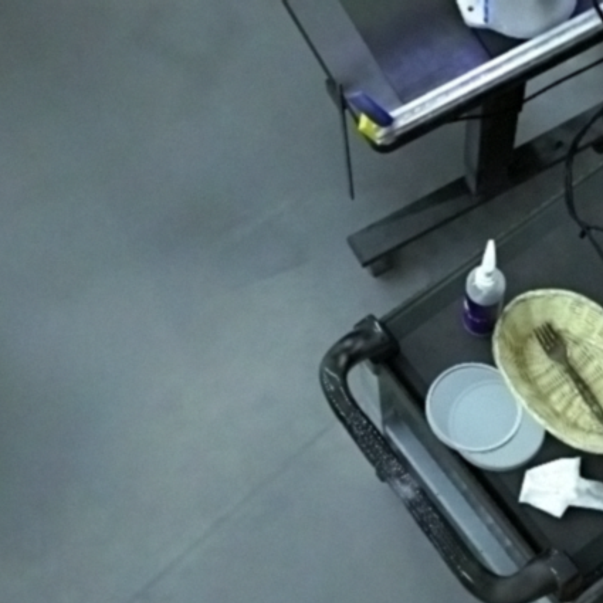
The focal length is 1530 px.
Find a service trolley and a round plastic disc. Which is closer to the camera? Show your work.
Service trolley: pixel (514, 558), depth ≈ 222.3 cm
Round plastic disc: pixel (494, 419), depth ≈ 190.4 cm
Compare the depths: 190.4 < 222.3
Closer: round plastic disc
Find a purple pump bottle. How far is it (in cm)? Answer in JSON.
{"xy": [483, 302], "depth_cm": 181.7}
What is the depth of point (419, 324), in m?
1.95
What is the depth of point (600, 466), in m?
1.92
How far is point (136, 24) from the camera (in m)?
2.92
